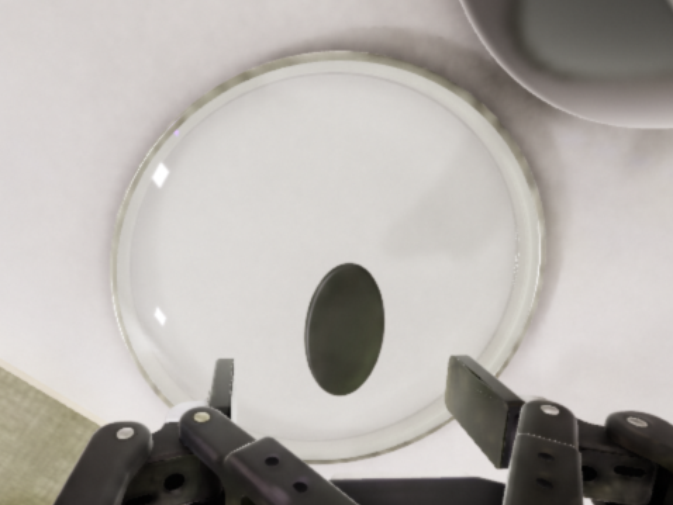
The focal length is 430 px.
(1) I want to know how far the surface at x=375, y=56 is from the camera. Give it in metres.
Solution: About 0.205 m.
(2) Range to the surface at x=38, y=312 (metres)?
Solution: About 0.220 m.
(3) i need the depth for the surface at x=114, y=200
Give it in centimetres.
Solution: About 21.4 cm.
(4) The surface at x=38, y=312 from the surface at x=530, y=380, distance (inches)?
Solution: About 12.0 in.
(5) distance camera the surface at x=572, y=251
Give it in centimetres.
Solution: About 27.1 cm.
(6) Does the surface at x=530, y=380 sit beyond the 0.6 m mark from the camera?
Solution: No.
